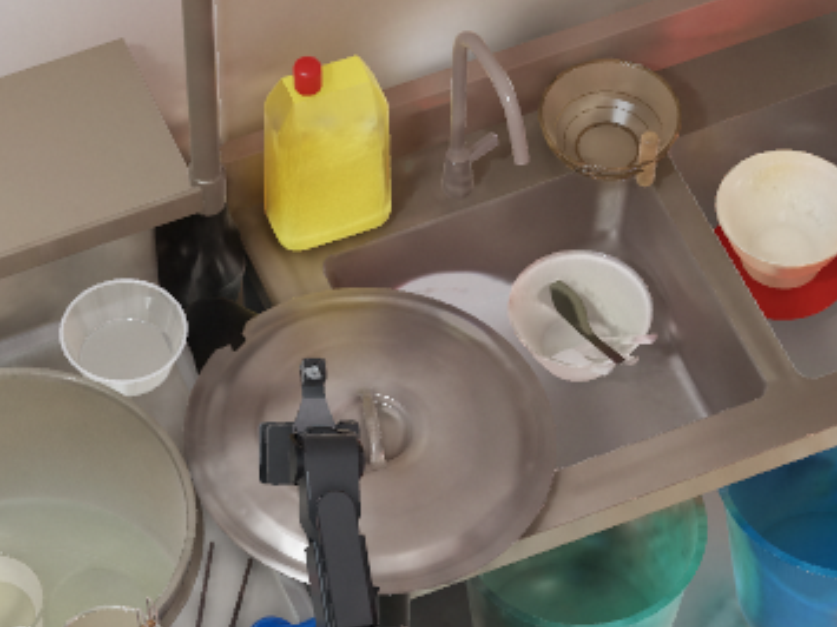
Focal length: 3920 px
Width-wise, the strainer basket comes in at 0.17 meters.
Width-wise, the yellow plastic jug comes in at 0.15 meters.
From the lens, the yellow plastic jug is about 4.50 meters away.
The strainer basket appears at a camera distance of 4.79 meters.
